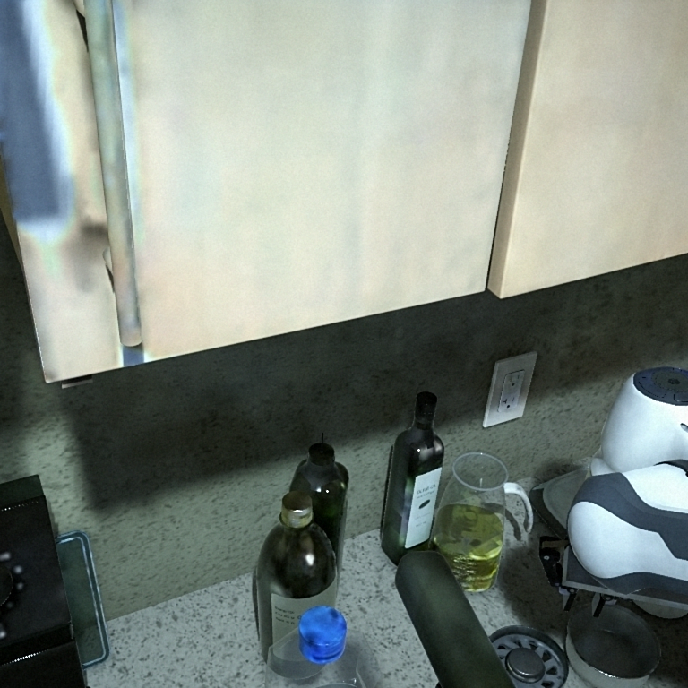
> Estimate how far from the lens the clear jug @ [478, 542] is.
The depth is 104.7 centimetres.
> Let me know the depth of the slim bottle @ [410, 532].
About 108.8 centimetres.
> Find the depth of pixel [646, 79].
Maybe 54.9 centimetres.
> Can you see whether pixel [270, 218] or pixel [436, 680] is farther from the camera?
My answer is pixel [436, 680].
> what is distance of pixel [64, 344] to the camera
46.1 centimetres, roughly.
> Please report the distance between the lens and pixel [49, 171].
That's 40.8 centimetres.
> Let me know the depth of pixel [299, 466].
The depth is 98.3 centimetres.
